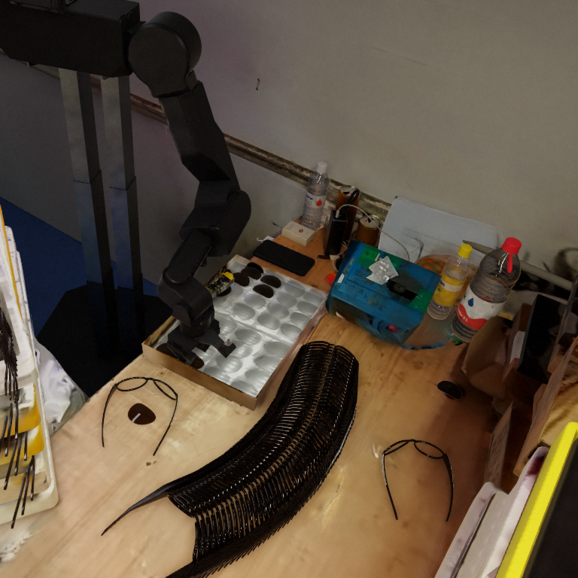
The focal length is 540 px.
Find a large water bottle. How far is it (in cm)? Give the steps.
Location: (485, 288)
Edges: (468, 285), (504, 304)
Size in the image = sqrt((504 - 468)**2 + (304 - 285)**2) = 41 px
Real size ~ 9.7 cm
Depth = focal length * real size / size in the image = 540 * 9.7 / 41 = 127.8 cm
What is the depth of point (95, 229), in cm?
149.0
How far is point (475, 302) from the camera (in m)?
1.355
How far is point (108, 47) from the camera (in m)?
1.032
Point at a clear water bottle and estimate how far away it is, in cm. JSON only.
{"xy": [311, 198], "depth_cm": 162.4}
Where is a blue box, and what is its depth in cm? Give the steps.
Location: (352, 285)
Edges: (337, 273), (425, 312)
Size in the image = sqrt((425 - 337)**2 + (312 - 273)**2) = 96 px
Real size ~ 24.2 cm
Depth = focal length * real size / size in the image = 540 * 24.2 / 96 = 136.1 cm
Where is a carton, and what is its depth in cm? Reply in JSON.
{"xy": [486, 348], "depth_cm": 129.1}
